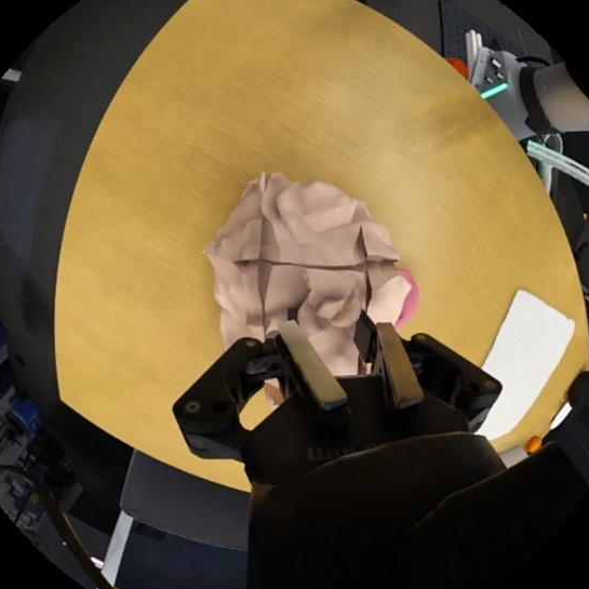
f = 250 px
**What is the true 3D distance from the point at x=339, y=145 to the point at x=545, y=262? Round it. Tell me briefly.**
Roughly 17 inches in a straight line.

**From where this photo was taken, how far away is the point at x=545, y=262? Round it. Tell me briefly.**
Looks like 11 inches.

**Ranking the point at x=339, y=145 and the point at x=459, y=324 by distance from the camera, which comes out farther? Tell me briefly.**
The point at x=459, y=324 is further.

